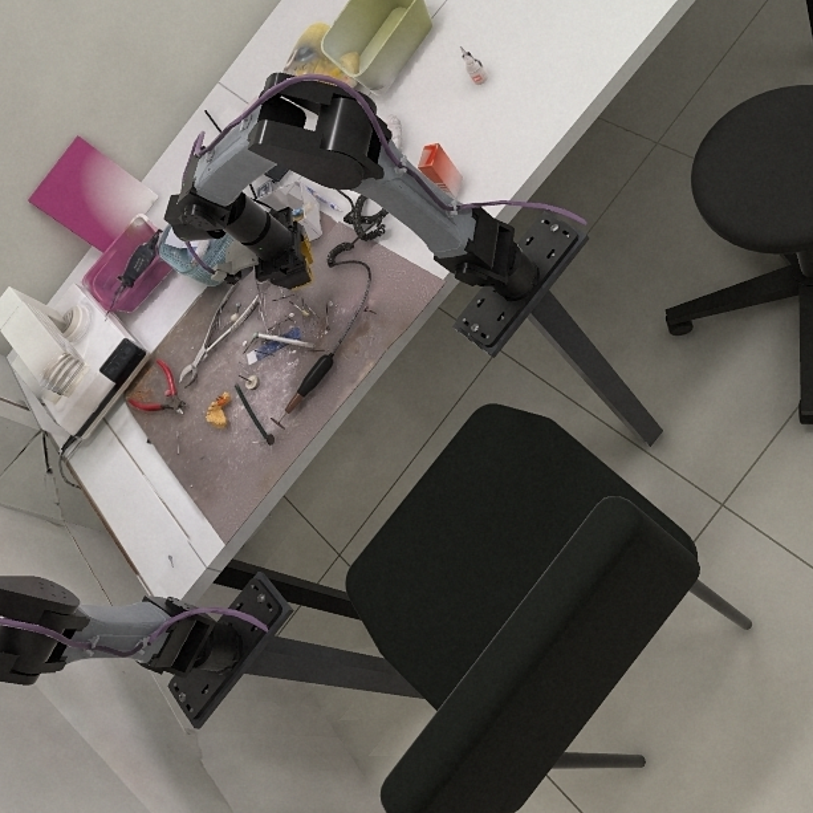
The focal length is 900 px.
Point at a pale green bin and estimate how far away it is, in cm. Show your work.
Position in the image: (379, 0)
Endpoints: (347, 3), (414, 51)
Size in pixels = √((414 - 347)² + (51 - 3)²) = 82 px
True size ≈ 14.7 cm
Depth = focal length · true size / size in pixels = 900 · 14.7 / 82 = 161.3 cm
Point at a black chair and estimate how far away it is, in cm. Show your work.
Position in the image: (529, 635)
Endpoints: (383, 807), (637, 490)
Size in pixels = √((637 - 383)² + (807 - 490)²) = 406 px
True size ≈ 38.4 cm
Depth = focal length · true size / size in pixels = 900 · 38.4 / 406 = 85.1 cm
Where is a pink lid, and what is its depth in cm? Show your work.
Position in the image: (112, 203)
Endpoints: (70, 229), (118, 166)
Size in pixels = √((118 - 70)² + (229 - 166)²) = 79 px
True size ≈ 14.9 cm
Depth = focal length · true size / size in pixels = 900 · 14.9 / 79 = 169.7 cm
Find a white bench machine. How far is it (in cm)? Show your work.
Position in the image: (94, 349)
Endpoints: (4, 291), (111, 406)
Size in pixels = √((111 - 4)² + (406 - 291)²) = 157 px
True size ≈ 27.0 cm
Depth = focal length · true size / size in pixels = 900 · 27.0 / 157 = 154.8 cm
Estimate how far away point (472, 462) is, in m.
1.430
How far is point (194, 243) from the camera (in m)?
1.559
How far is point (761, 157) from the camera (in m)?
1.411
